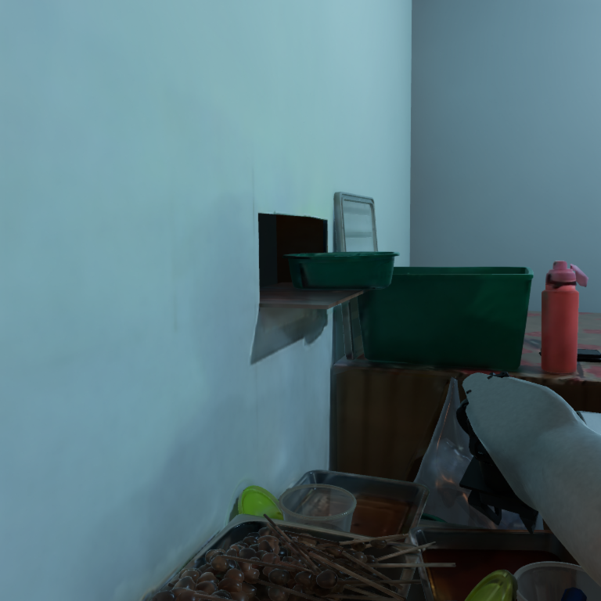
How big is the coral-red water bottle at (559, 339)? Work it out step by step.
Physical size ≈ 21.9 cm
Edge pixels: (559, 373), (560, 286)
Size in the image = √((560 − 559)² + (373 − 286)²) = 87 px
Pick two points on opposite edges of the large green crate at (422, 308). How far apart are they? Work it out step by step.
Physical size ≈ 43.4 cm
Edge pixels: (359, 318), (526, 318)
Size in the image = 526 − 359 = 167 px
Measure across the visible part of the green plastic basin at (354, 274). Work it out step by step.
Physical size ≈ 24.6 cm
Edge pixels: (289, 270), (393, 270)
Size in the image = 393 − 289 = 104 px
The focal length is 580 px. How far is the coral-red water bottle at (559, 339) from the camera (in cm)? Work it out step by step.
Distance from the camera = focal length × physical size / size in the image = 580 × 21.9 / 87 = 146.0 cm
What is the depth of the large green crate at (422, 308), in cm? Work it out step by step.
Distance from the camera = focal length × physical size / size in the image = 580 × 43.4 / 167 = 150.7 cm
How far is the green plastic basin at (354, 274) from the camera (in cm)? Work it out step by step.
Distance from the camera = focal length × physical size / size in the image = 580 × 24.6 / 104 = 137.2 cm
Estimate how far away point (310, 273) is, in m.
1.358
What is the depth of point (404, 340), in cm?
158.8
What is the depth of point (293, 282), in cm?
139.1
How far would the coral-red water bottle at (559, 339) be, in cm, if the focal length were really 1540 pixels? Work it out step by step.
Distance from the camera = focal length × physical size / size in the image = 1540 × 21.9 / 87 = 387.7 cm
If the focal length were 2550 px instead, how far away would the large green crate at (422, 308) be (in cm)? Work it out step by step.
Distance from the camera = focal length × physical size / size in the image = 2550 × 43.4 / 167 = 662.7 cm
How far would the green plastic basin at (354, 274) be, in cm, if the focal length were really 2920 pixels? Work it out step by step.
Distance from the camera = focal length × physical size / size in the image = 2920 × 24.6 / 104 = 690.7 cm
